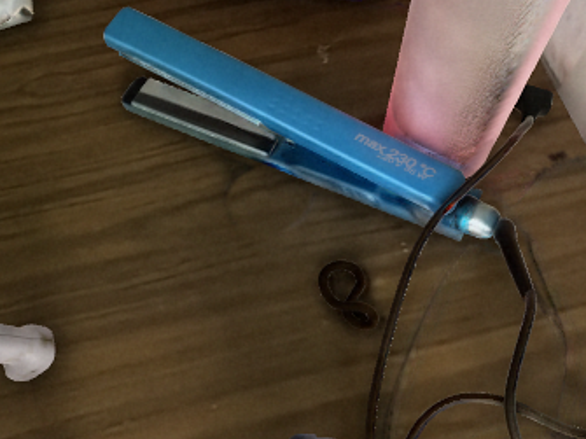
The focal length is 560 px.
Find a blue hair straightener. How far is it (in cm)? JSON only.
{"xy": [252, 100], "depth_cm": 34.0}
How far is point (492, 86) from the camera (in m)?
0.29
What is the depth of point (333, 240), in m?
0.37
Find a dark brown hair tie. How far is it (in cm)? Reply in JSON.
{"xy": [371, 312], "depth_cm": 33.8}
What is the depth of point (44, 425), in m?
0.33
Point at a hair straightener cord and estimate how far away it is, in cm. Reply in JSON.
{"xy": [537, 100], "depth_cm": 38.5}
